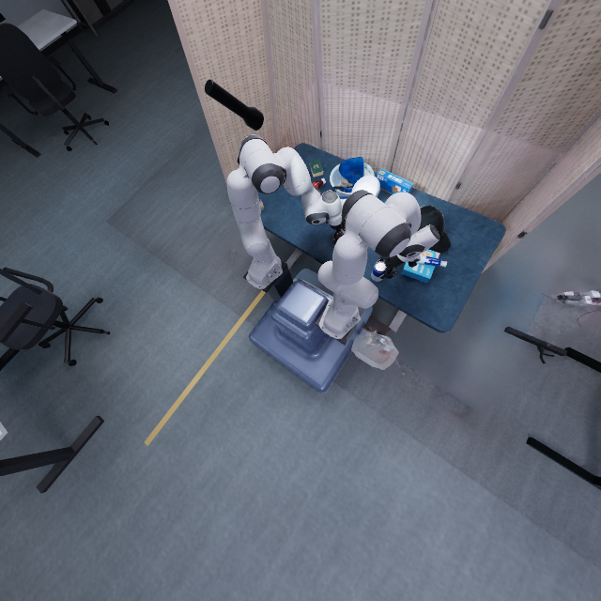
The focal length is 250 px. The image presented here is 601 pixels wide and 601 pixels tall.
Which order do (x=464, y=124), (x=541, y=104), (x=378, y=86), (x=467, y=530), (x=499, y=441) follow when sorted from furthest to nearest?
(x=499, y=441) → (x=467, y=530) → (x=378, y=86) → (x=464, y=124) → (x=541, y=104)

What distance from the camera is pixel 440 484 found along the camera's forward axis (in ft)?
5.371

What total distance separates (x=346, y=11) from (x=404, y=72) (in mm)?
383

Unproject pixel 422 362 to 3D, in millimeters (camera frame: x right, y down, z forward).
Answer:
(912, 468, 1905)

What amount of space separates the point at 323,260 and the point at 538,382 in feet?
5.747

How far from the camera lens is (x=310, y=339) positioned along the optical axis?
1.383 meters

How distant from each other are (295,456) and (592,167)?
2.103m

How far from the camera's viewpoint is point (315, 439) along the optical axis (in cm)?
181.6

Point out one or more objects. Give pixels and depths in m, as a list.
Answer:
- light blue box (425,271): 1.291 m

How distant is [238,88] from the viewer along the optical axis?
1695 millimetres

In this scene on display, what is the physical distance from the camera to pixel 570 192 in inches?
39.46

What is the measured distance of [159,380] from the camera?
6.918 ft

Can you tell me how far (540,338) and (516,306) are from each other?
0.876 ft

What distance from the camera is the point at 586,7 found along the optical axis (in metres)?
0.791

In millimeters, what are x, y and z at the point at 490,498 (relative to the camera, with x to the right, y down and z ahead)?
(1184, 1231, 1582)

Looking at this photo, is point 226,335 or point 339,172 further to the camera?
point 226,335

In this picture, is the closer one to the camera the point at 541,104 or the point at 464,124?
the point at 541,104

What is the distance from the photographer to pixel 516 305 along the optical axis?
1965 millimetres
